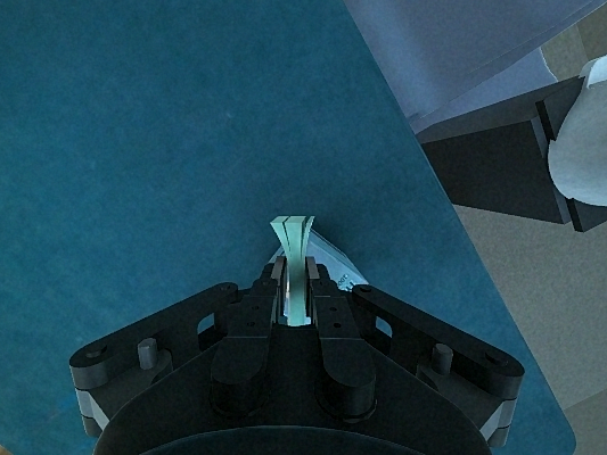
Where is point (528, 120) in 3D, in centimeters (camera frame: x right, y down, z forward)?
(25.4, -12.3, 28.0)

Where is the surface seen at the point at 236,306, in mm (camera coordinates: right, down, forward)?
(-30, 35, 104)

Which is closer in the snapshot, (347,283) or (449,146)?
(347,283)

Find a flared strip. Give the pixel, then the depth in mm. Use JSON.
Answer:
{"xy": [290, 238], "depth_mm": 136}

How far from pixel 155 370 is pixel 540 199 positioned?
0.44m

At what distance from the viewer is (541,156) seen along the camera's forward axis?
0.947 feet

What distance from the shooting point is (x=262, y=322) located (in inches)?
2.93

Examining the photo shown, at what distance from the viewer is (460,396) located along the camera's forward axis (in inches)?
2.61

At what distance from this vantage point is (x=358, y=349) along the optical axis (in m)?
0.06

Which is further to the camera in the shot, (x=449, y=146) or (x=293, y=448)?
(x=449, y=146)

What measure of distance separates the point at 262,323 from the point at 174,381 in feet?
0.09

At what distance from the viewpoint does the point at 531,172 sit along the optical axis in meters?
0.31

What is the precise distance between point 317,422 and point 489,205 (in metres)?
0.48

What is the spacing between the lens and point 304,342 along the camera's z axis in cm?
7.5

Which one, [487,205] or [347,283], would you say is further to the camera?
[487,205]

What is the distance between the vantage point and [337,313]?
0.08 metres

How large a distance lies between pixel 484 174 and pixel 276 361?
0.45 metres

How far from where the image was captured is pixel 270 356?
6.9 centimetres
